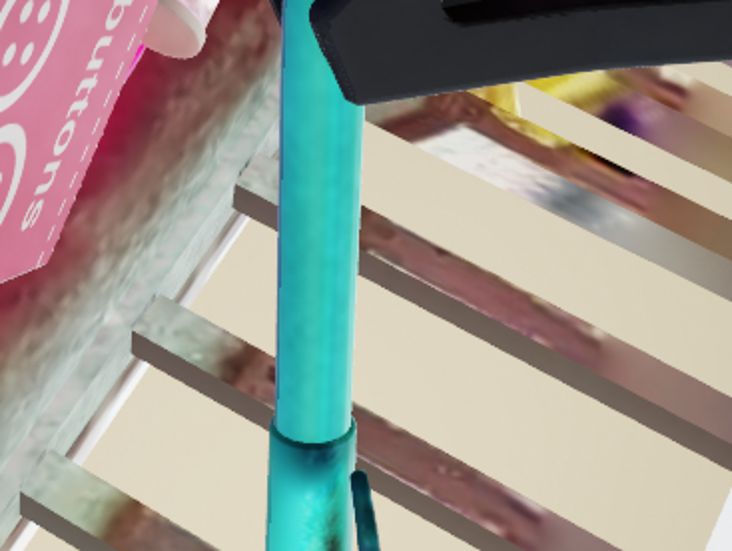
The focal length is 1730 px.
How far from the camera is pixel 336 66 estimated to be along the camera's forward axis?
21.5 cm

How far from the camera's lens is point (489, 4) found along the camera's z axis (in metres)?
0.223

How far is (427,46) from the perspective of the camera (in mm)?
217

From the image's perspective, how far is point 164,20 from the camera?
0.476 m

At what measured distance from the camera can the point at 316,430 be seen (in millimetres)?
242

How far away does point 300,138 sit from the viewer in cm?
22.2

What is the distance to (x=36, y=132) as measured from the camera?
367 mm
